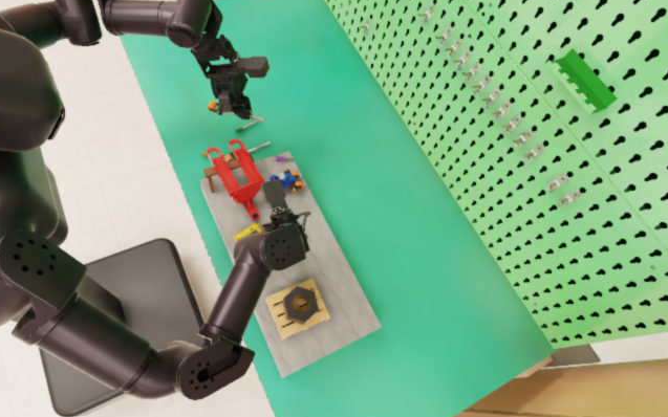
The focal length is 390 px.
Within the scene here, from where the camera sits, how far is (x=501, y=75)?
112.8 cm

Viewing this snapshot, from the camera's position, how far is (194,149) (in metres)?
1.34

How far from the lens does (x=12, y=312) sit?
493 millimetres

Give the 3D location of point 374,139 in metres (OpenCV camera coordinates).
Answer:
(0.153, -0.260, 1.519)

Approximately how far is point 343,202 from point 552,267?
2.177 feet

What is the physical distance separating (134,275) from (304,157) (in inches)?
36.26

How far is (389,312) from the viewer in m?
1.24

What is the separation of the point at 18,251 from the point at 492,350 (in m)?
1.25

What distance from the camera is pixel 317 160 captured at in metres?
1.43

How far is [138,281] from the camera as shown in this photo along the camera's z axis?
1.63 m

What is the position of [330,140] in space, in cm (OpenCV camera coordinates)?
(-1.5, -25.1, 147.5)

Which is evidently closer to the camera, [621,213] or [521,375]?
[621,213]

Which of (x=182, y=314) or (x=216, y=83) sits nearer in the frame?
(x=216, y=83)

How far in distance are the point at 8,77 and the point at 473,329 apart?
1.29 metres

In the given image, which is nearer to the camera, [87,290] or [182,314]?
[87,290]

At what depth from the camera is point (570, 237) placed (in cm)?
110.7

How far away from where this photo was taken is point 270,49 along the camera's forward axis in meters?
1.61
